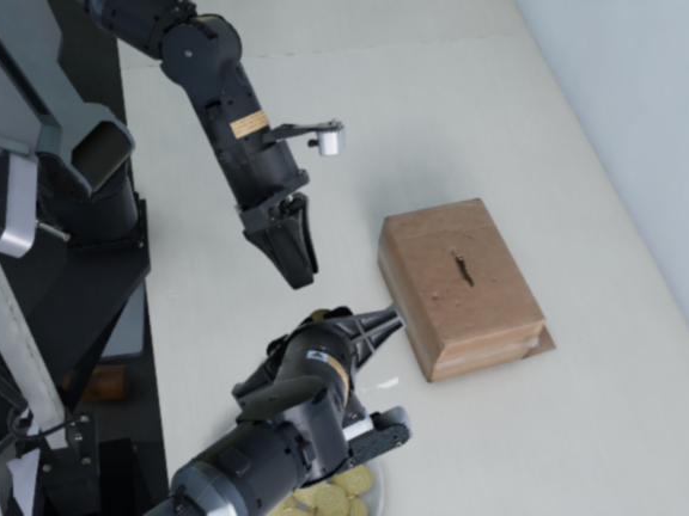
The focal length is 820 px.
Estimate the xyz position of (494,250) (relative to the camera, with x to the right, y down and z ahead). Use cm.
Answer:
(18.7, -1.0, 101.7)

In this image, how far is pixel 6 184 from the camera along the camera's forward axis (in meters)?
0.562

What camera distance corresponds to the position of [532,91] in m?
1.346

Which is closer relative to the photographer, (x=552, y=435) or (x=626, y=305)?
(x=552, y=435)

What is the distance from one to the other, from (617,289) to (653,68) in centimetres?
30.2

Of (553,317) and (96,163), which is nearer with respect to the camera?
(96,163)

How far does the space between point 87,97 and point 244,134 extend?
173.1cm

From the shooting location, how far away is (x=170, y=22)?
713 mm

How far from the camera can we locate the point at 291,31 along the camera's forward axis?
1.386 m

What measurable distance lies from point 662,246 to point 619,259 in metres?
0.060

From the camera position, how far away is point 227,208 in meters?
1.160

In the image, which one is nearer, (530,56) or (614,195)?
(614,195)

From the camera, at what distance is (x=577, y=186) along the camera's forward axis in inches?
48.42

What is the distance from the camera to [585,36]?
1.253 meters

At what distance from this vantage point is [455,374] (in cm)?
101.5

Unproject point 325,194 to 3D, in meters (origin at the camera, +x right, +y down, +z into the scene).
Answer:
(-0.027, -0.092, 1.188)

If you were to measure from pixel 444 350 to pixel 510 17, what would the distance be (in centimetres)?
76.1
